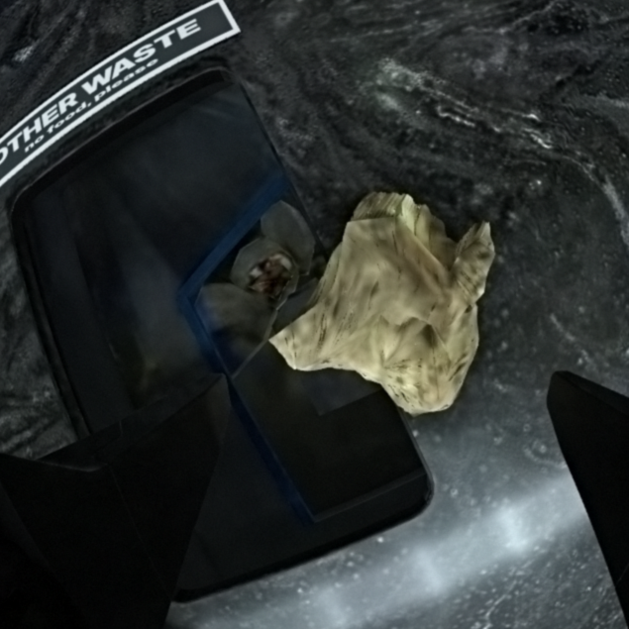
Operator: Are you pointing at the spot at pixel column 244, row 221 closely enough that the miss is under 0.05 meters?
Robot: no
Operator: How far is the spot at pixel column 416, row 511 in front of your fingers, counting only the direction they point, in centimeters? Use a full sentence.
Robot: To be level with the spot at pixel column 416, row 511, the gripper must still advance 3.7 centimeters.
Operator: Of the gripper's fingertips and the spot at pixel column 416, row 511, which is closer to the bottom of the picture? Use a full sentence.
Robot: The spot at pixel column 416, row 511 is closer to the bottom edge than the gripper's fingertips.
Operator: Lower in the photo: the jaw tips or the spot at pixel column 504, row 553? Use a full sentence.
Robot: The spot at pixel column 504, row 553 is lower in the photo.
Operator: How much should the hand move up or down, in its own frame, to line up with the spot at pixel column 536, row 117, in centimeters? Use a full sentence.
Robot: The gripper's vertical error to the spot at pixel column 536, row 117, expressed in its own frame, is 8.3 centimeters up.
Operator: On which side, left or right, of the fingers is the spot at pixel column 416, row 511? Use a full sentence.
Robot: In the photo, the spot at pixel column 416, row 511 is found to the right of the gripper.
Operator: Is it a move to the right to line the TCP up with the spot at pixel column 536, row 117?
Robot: yes
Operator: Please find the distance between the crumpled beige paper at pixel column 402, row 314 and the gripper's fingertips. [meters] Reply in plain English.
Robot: Straight-line range from the fingertips to the crumpled beige paper at pixel column 402, row 314: 0.042 meters.
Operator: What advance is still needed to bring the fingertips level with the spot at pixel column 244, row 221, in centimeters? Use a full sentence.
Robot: Along the gripper's pointing direction, the spot at pixel column 244, row 221 lies ahead of the fingertips by 34.7 centimeters.
